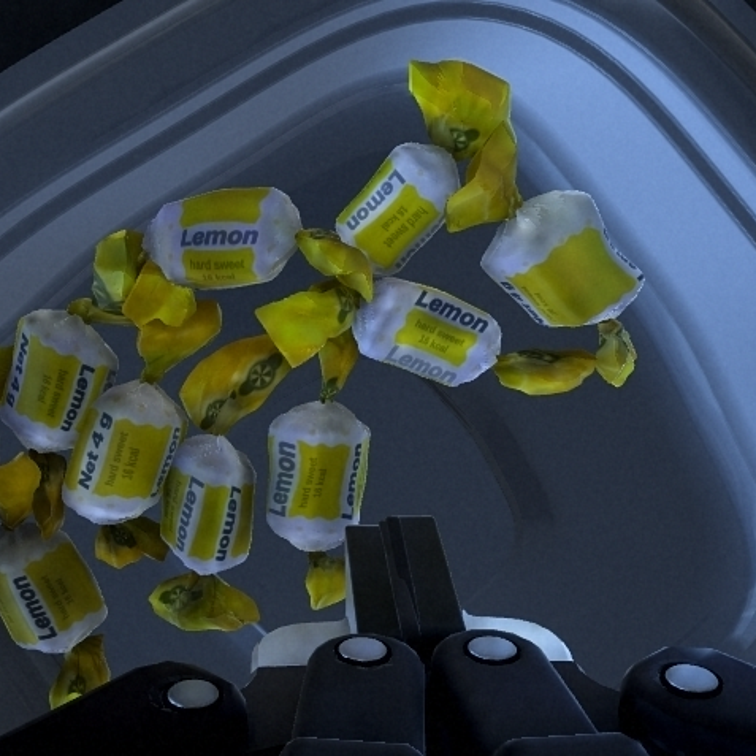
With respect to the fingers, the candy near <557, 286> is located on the right.
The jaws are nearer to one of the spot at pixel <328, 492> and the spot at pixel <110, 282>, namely the spot at pixel <328, 492>.
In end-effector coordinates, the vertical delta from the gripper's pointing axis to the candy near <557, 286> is 1.6 inches up.
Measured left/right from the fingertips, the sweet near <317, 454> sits 0.4 inches left.
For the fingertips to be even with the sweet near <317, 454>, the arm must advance 1.2 inches.
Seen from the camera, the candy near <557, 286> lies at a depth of 6.8 inches.
